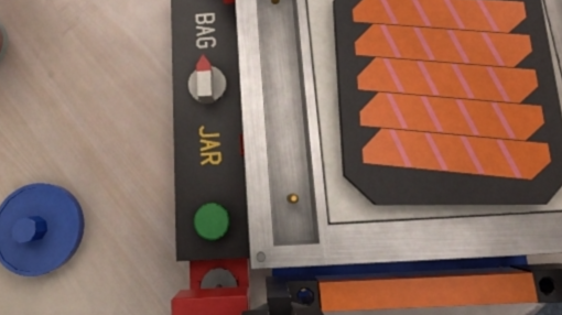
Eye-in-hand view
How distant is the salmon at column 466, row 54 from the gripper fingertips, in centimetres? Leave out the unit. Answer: 18.4
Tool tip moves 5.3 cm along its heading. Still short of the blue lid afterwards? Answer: yep
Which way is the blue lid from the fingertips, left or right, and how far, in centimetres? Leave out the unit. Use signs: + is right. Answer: -17.4
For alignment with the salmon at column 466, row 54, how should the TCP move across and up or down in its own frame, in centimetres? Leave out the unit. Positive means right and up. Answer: 11.5, 14.3
